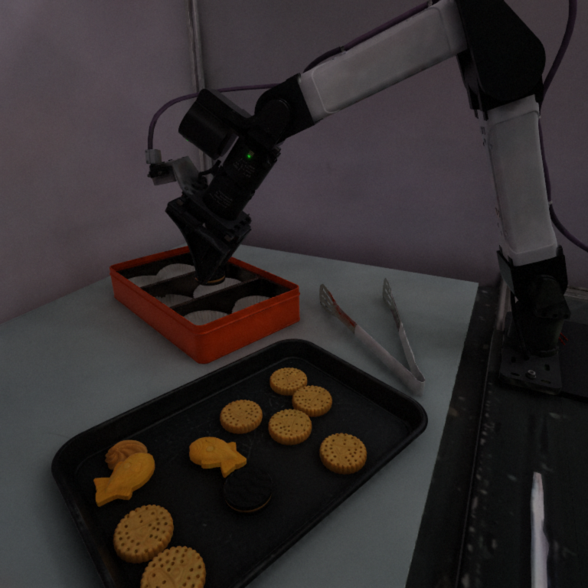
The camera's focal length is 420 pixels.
Compute the norm of the vector from the orange fish shaped cookie at [136, 469] to the orange box at [217, 341]. -> 227 mm
the depth at the orange fish shaped cookie at [136, 469]? -> 407 mm
Say the depth of the spot at pixel [500, 118]. -> 469 mm
I'd like the distance from the camera to the orange box at [217, 341]. -> 605 mm
Which is the more distant of the spot at pixel [320, 81] and the spot at pixel [222, 571]? -> the spot at pixel [320, 81]
